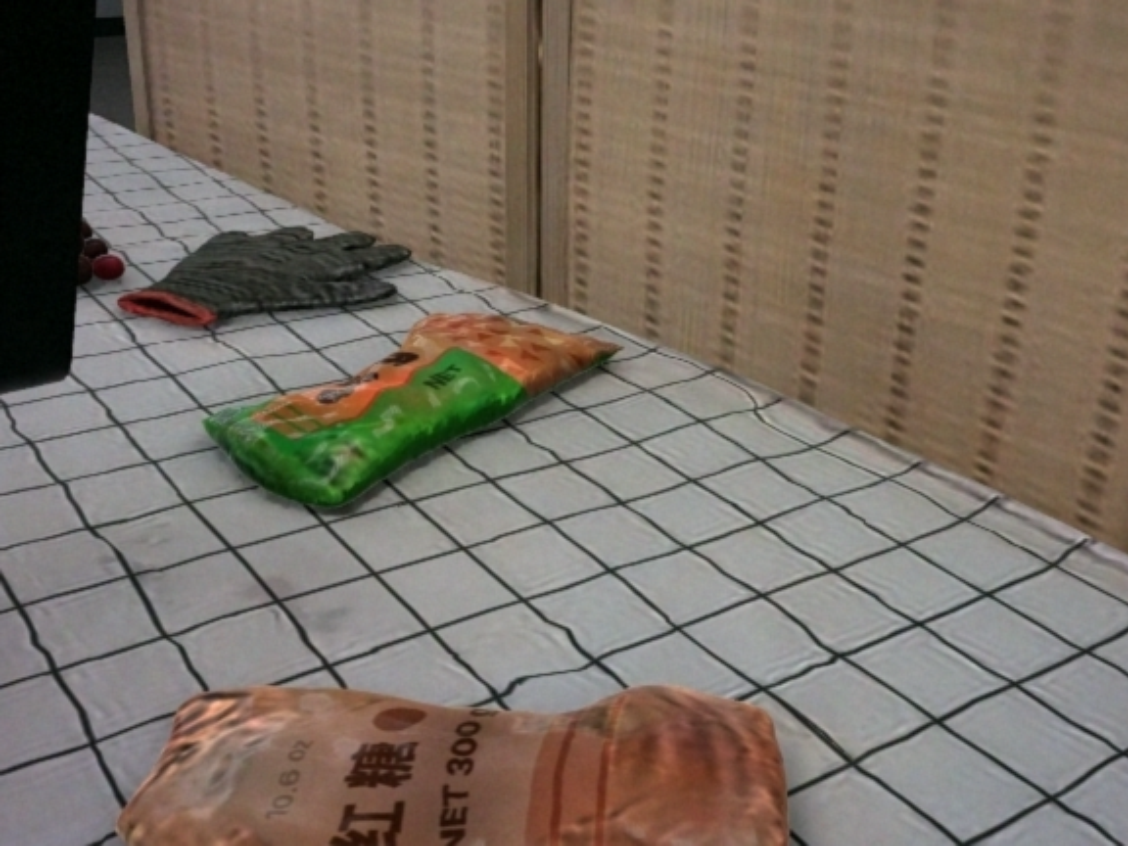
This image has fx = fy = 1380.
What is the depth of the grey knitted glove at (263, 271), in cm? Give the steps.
Real span: about 15.8 cm
Opposite edges: (147, 287), (410, 252)
Span in pixels = sqrt((410 - 147)^2 + (287 - 252)^2) = 265 px
Depth = focal length * real span / span in pixels = 1380 * 15.8 / 265 = 82.3 cm
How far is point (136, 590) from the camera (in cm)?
50.1
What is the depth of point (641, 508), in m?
0.58
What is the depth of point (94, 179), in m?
1.02
